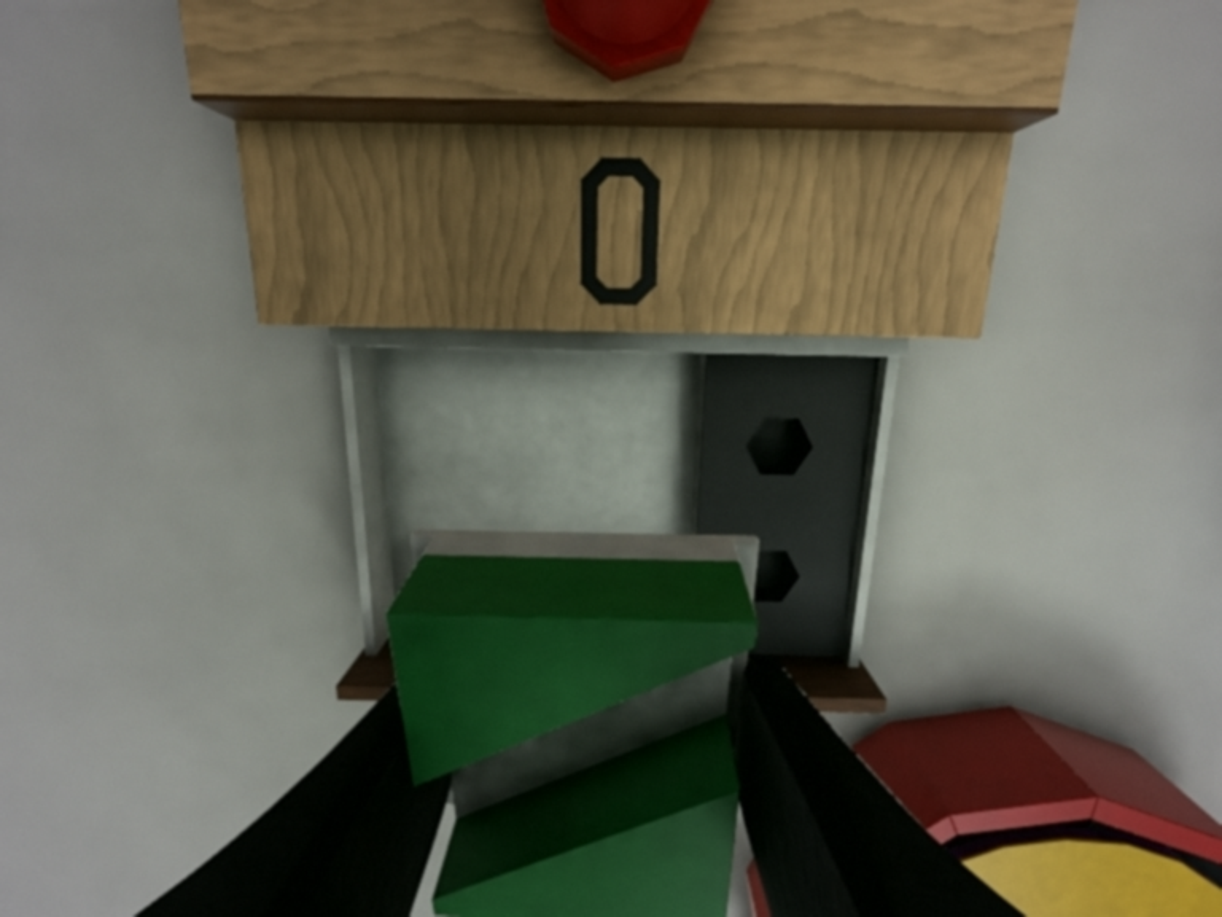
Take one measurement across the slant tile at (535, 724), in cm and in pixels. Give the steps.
Actual size ≈ 5.0 cm
Opposite edges: (402, 722), (736, 728)
Size in the image = √((736 − 402)² + (728 − 722)²) = 334 px
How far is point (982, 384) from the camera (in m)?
0.17
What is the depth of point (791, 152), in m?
0.12
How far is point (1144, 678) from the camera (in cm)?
19.7
